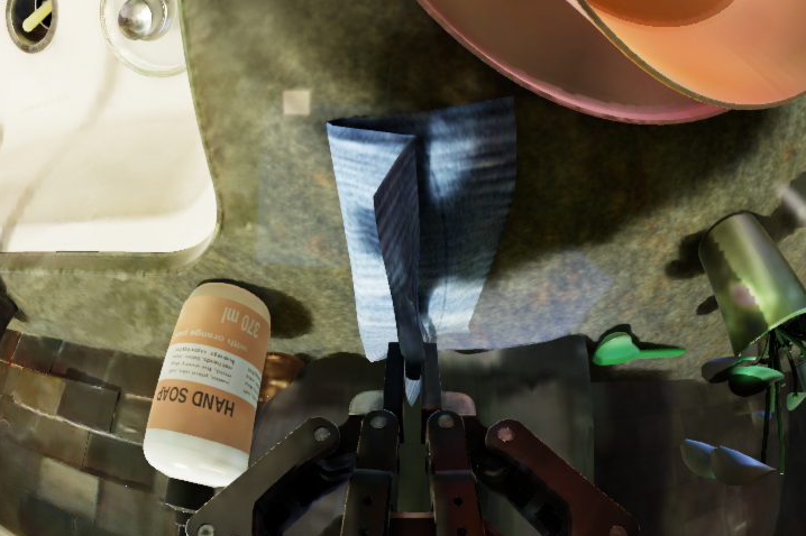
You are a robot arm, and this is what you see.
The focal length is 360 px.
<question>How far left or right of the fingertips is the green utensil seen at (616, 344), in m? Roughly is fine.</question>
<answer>0.18 m right</answer>
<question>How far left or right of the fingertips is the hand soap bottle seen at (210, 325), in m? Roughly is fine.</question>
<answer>0.12 m left</answer>
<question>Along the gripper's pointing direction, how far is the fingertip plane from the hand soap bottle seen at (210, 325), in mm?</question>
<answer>38 mm</answer>
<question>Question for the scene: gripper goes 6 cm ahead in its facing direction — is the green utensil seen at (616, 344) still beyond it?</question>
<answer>yes</answer>
